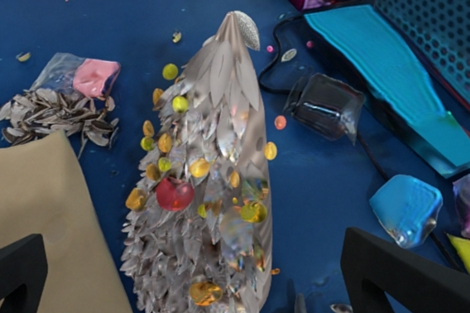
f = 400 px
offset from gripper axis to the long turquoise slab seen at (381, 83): right by 171 mm / down by 21 mm
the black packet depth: 349 mm
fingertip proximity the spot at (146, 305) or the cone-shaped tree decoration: the cone-shaped tree decoration
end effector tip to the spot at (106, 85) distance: 276 mm
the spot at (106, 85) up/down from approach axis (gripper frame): down by 24 mm
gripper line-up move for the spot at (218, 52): right by 9 mm / up by 48 mm
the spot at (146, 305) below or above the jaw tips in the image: below
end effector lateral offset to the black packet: right by 117 mm
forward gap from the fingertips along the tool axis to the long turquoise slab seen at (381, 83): 260 mm
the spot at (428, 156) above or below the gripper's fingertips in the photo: above
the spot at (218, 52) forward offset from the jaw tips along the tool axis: 52 mm
